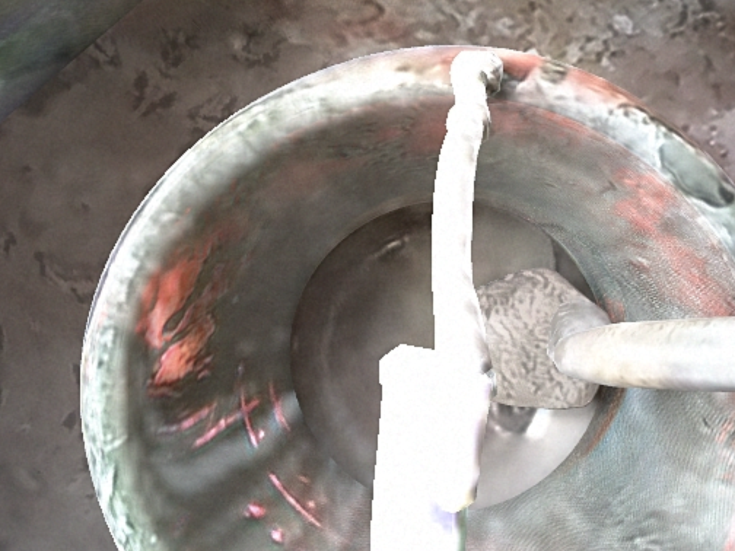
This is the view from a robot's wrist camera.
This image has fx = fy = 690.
<question>distance camera the surface at column 133, row 452</question>
<answer>11.7 in</answer>
<question>Along the viewing direction, how far away is the trowel at column 559, row 349?</question>
<answer>12.8 in</answer>
<question>Find the distance between the surface at column 306, row 177 and the camera.</question>
<answer>12.4 in</answer>
<question>Along the viewing direction, how far away is the surface at column 430, row 168?</question>
<answer>13.5 in</answer>
<question>Estimate the distance between the camera and the surface at column 398, row 121.</question>
<answer>11.3 in</answer>
<question>Compute the depth of the surface at column 721, row 303 in camera coordinates.</question>
<answer>11.2 in</answer>
